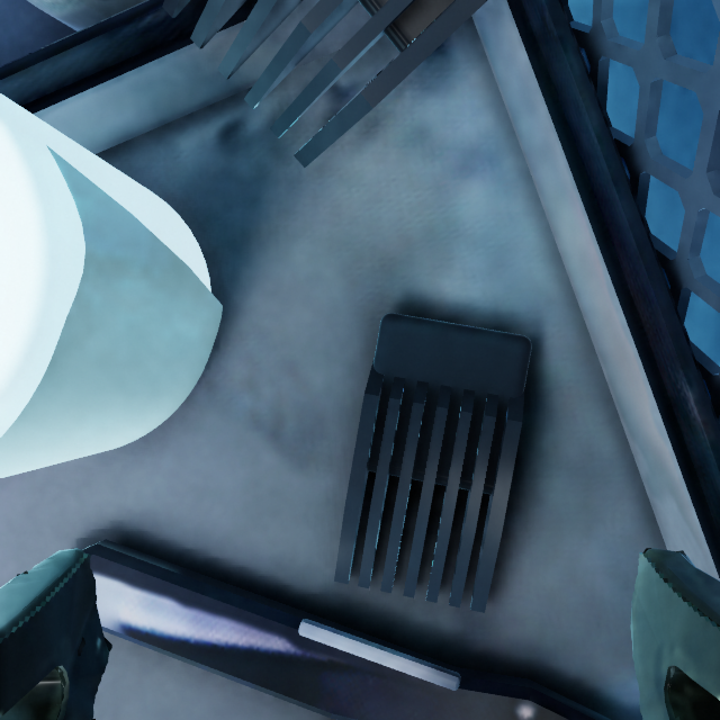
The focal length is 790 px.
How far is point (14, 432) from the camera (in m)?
0.11
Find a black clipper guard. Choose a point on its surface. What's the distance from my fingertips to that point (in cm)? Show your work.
Where the fingertips would meet: at (365, 590), depth ≈ 10.1 cm
Black clipper guard: at (438, 402), depth ≈ 17.0 cm
Forward = object depth - fingertip depth = 17.0 - 10.1 = 6.9 cm
Right of the fingertips ≈ 1.6 cm
Down from the fingertips ≈ -2.0 cm
Distance = √(forward² + right² + down²) = √(6.9² + 1.6² + (-2.0)²) = 7.4 cm
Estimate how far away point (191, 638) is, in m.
0.18
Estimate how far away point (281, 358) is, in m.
0.18
